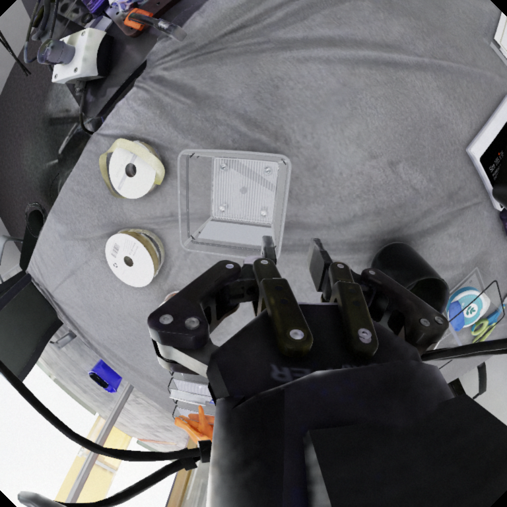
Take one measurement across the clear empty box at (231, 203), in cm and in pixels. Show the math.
Physical size: about 10.2 cm
Opposite edges: (177, 199), (286, 208)
Apparent size = sqrt((286 - 177)^2 + (208 - 199)^2) = 109 px
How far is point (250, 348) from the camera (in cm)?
7.7
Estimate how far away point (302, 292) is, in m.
0.36
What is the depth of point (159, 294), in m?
0.40
